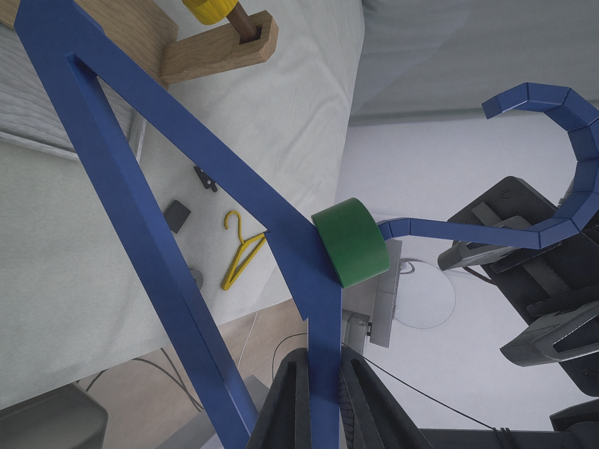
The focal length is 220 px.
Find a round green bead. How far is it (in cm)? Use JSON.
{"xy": [358, 252], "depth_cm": 5.4}
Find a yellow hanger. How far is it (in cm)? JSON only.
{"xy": [225, 287], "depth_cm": 44.4}
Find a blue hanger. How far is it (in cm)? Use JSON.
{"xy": [54, 27], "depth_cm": 5.6}
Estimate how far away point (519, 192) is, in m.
0.13
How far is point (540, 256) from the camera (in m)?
0.12
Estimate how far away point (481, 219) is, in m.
0.15
